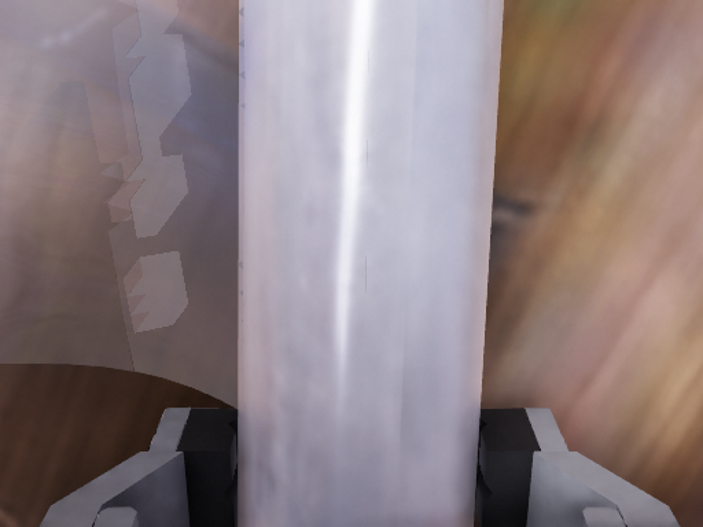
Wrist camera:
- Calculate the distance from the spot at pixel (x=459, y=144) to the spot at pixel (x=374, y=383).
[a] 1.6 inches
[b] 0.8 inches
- [a]
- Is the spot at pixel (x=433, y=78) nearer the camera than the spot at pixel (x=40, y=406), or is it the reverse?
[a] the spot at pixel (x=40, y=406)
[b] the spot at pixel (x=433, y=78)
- [b]
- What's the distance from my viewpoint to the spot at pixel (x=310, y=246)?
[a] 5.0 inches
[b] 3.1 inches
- [a]
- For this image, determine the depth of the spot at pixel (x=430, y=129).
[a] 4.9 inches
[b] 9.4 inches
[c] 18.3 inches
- [a]
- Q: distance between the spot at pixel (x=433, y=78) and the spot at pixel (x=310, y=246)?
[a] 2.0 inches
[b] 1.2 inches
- [b]
